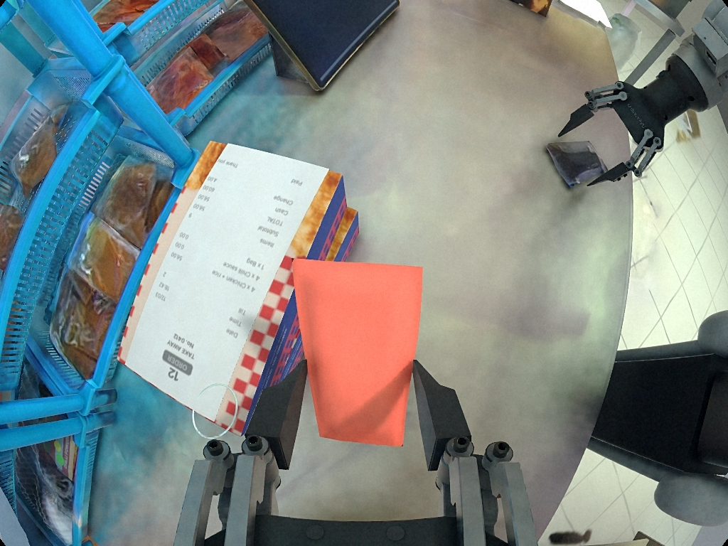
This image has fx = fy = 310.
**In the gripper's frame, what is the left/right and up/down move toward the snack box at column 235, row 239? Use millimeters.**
Roughly 79 millimeters left and 50 millimeters up.

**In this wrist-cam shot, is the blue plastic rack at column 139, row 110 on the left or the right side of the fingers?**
Going by the photo, left.

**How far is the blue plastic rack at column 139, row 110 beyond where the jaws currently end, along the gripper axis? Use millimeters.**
74 millimeters in the pointing direction.

